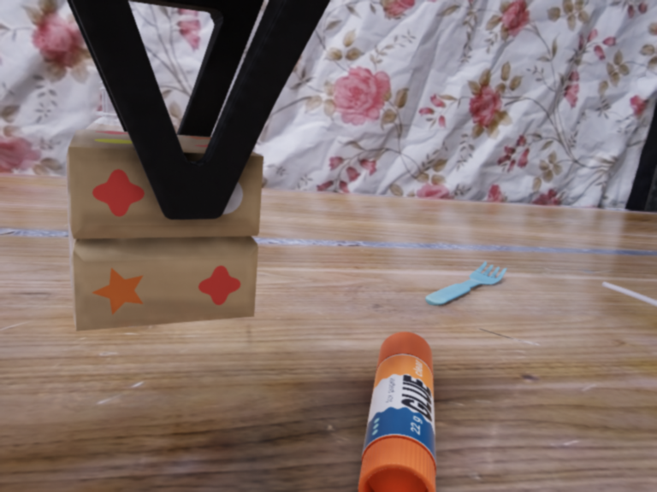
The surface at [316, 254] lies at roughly 46 centimetres from the camera.
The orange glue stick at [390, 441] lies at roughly 18 centimetres from the camera.
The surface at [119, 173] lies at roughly 12 centimetres from the camera.
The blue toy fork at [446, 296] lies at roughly 38 centimetres from the camera.
